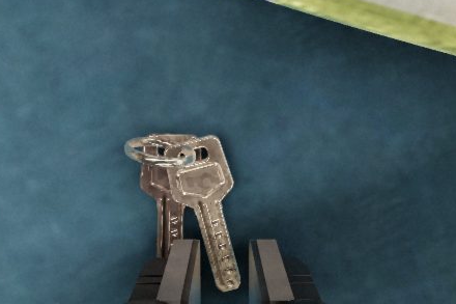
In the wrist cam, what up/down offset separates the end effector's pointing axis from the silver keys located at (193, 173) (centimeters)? 2.7 cm up relative to the gripper axis.
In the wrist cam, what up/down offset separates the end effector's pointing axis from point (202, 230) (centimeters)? 1.1 cm up relative to the gripper axis.
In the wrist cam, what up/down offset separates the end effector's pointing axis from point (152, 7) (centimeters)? 7.1 cm up relative to the gripper axis.
